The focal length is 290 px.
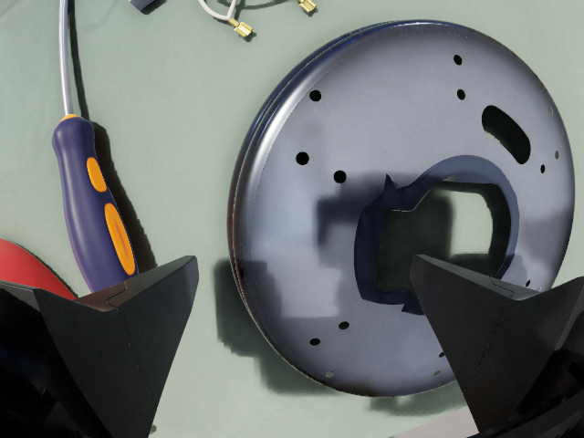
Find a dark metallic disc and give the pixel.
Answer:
[411,121]

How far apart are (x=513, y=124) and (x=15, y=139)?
343 millimetres

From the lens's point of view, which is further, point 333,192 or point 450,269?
point 333,192

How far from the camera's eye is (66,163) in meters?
0.115

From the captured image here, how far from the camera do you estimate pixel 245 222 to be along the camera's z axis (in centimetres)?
12.3

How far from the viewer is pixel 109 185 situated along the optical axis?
0.475 feet

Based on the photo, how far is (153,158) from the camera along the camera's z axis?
143 mm

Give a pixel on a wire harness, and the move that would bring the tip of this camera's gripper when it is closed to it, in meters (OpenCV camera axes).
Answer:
(244, 26), offset (-0.031, -0.118, 0.015)

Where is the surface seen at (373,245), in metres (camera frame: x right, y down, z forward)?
(0.037, 0.012, 0.125)

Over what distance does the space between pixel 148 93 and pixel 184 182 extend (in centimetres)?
5.5

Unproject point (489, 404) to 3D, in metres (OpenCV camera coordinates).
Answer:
(0.057, 0.054, 0.057)

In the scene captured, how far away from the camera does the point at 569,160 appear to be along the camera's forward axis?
121 mm

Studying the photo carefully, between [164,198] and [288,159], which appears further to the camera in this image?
[164,198]

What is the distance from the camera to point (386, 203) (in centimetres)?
12.1

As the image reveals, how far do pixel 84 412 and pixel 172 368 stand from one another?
0.521ft

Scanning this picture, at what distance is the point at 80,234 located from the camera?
11.7 cm

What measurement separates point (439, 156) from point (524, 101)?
70 mm

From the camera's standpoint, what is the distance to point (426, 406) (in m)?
0.203

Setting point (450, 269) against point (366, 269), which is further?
point (366, 269)
